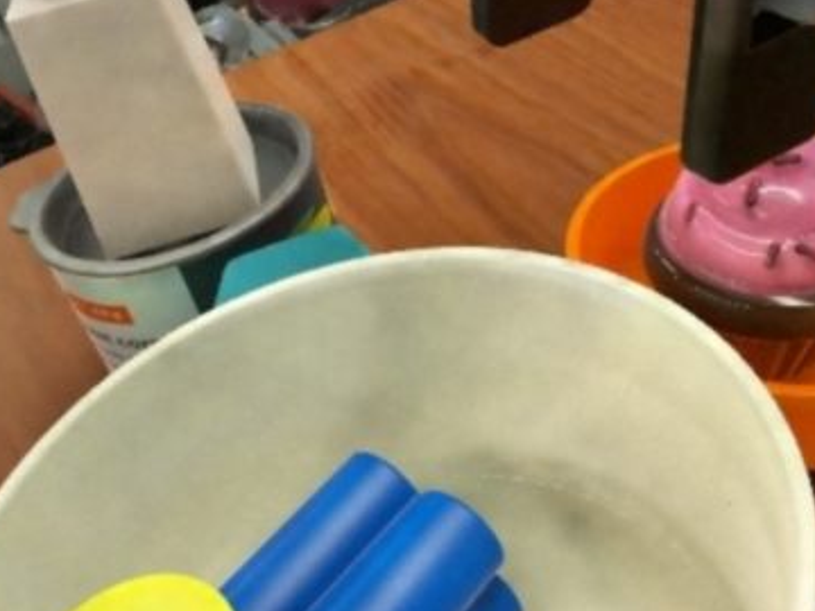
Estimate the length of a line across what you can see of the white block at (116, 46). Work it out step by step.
True span ≈ 3.7 cm
Edges: (31, 83), (192, 14)
Apparent span = √((192 - 31)² + (83 - 14)²) = 175 px
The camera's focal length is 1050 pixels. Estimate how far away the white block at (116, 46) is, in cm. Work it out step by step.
Distance = focal length × true span / apparent span = 1050 × 3.7 / 175 = 22.2 cm
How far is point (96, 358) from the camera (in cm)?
28.9
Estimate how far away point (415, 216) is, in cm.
31.2
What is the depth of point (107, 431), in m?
0.182
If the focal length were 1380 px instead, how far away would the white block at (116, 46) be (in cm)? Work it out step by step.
Distance = focal length × true span / apparent span = 1380 × 3.7 / 175 = 29.2 cm
